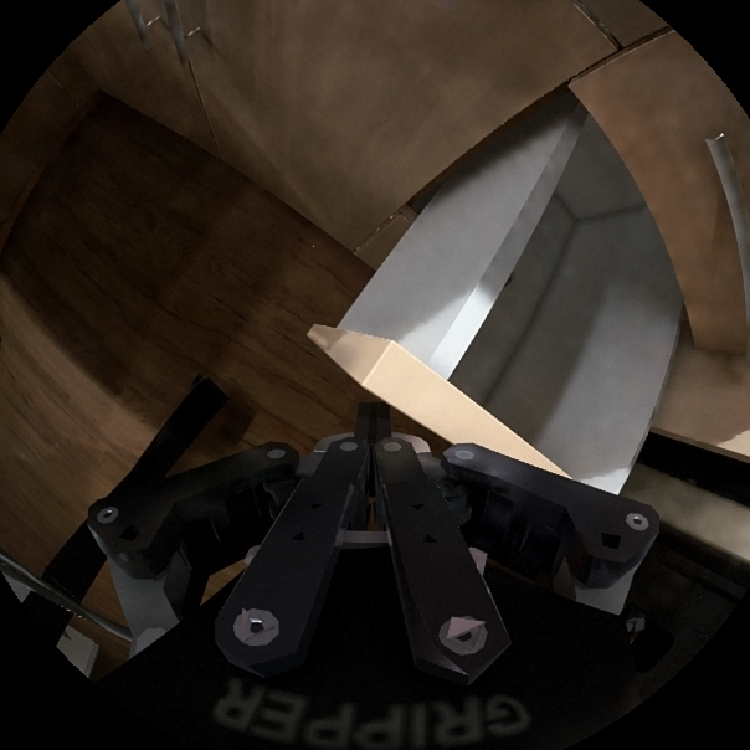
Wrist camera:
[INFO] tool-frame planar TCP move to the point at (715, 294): Right by 0.28m, up by 0.07m
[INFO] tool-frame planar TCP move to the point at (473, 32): Right by 0.06m, up by 0.23m
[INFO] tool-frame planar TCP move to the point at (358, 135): Left by 0.02m, up by 0.24m
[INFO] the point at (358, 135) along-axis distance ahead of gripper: 0.20m
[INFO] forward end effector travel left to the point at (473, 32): 0.03m
